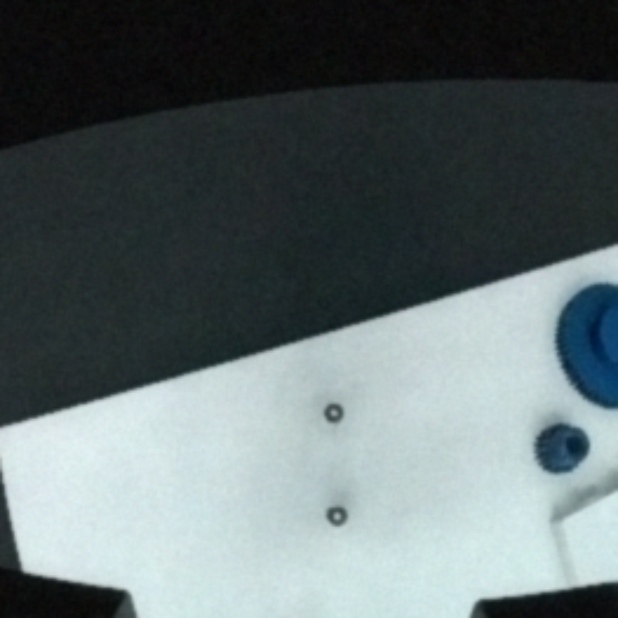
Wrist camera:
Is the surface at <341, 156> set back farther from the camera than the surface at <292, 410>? Yes
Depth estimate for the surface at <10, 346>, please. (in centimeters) About 23.5 centimeters
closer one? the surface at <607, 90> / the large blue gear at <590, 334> The large blue gear at <590, 334>
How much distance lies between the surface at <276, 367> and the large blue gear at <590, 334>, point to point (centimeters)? About 14.7 centimeters
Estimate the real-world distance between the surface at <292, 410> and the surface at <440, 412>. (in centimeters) About 6.4 centimeters
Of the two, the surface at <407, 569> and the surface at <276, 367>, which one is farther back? The surface at <276, 367>
